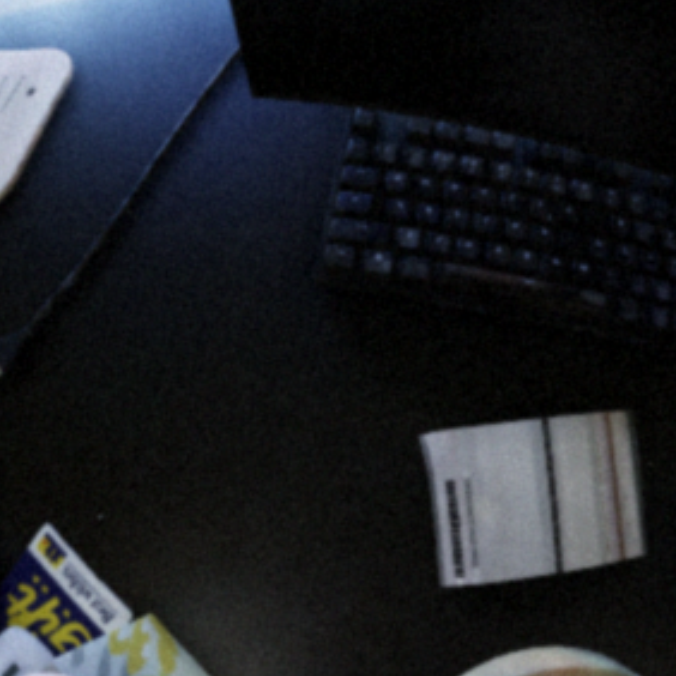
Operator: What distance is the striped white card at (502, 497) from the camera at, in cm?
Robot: 34.3 cm
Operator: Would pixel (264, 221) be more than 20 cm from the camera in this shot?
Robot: yes
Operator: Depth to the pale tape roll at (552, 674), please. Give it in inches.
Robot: 5.3 in
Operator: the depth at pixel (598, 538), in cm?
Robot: 33.2 cm
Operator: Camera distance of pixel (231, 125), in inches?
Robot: 17.3 in
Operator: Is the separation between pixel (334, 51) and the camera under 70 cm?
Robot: yes
